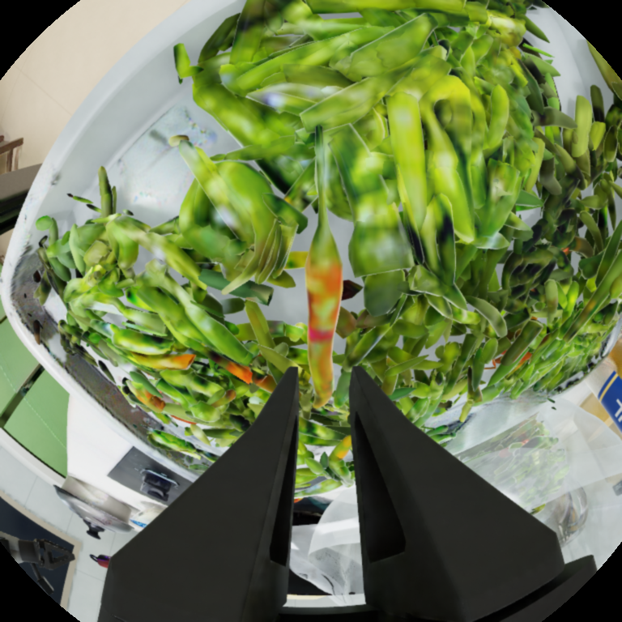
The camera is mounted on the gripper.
Q: Determine the left-right offset of point (415,58) from the fingertips. Measure in m. A rough figure will do.
A: right 0.02 meters
Q: How far apart are the jaw tips and point (65,359), in m? A rough figure will do.
A: 0.18 meters
Q: How far away from the fingertips is the long chili at (317,287), in m? A rough figure will do.
A: 0.03 meters
Q: L/R offset to point (548,372) from the tips, in m? A rough figure will do.
A: right 0.17 meters
Q: what depth is point (415,58) at
Measure in m. A rough figure will do.
A: 0.04 meters
Q: In the direction the gripper is pointing, how far off is point (548,372), in m? A rough figure will do.
A: 0.03 meters
